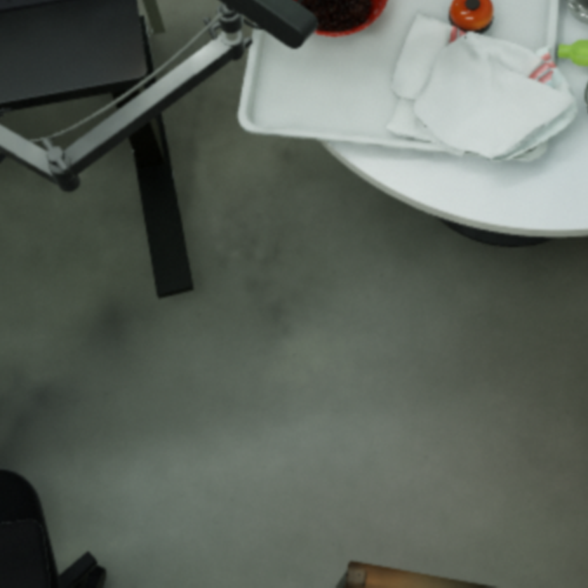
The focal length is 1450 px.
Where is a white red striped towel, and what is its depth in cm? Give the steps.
Location: (498, 120)
Edge pixels: (426, 86), (575, 113)
Apparent size = √((575 - 426)² + (113 - 86)²) = 151 px
True size ≈ 21.8 cm
Depth = focal length × true size / apparent size = 1450 × 21.8 / 151 = 209.3 cm
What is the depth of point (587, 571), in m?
2.54
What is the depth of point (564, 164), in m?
2.09
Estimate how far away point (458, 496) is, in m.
2.61
